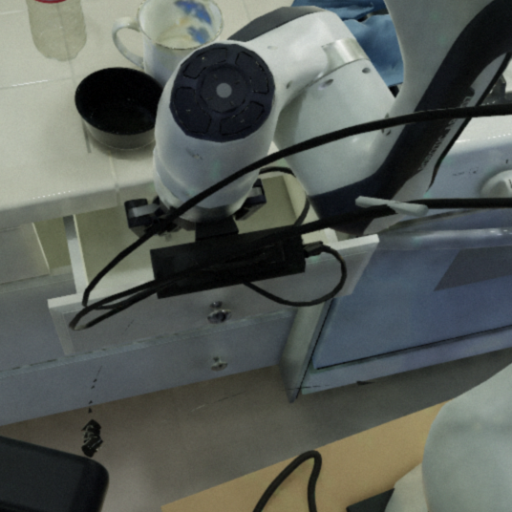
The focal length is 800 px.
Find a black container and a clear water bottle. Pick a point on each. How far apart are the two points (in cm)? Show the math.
Black container: at (112, 98), depth ≈ 90.0 cm
Clear water bottle: at (53, 32), depth ≈ 87.8 cm
Offset in the image plane ≈ 9.2 cm
Depth offset = 90.0 - 87.8 = 2.2 cm
Total distance = √(offset in the image plane² + depth offset²) = √(9.2² + 2.2²) = 9.5 cm
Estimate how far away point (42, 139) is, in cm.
87.6
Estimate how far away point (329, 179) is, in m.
0.579
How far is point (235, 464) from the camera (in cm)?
164.2
